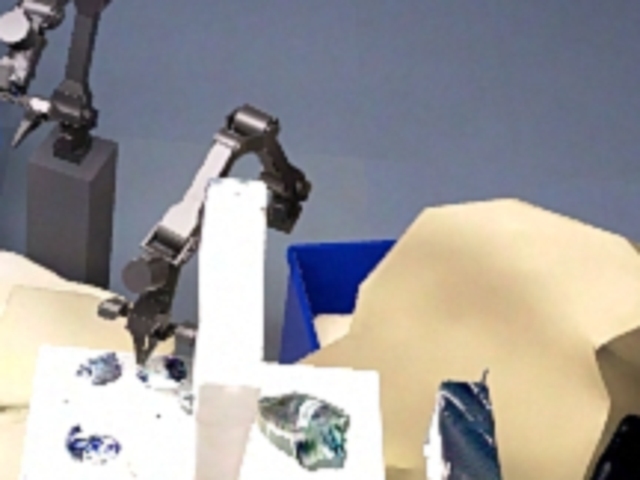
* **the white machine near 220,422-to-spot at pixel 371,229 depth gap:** 1.93 m
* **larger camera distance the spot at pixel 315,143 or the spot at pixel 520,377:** The spot at pixel 315,143
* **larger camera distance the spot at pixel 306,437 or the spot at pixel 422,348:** The spot at pixel 422,348
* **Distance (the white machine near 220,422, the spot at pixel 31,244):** 1.09 m
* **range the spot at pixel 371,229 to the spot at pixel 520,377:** 1.15 m
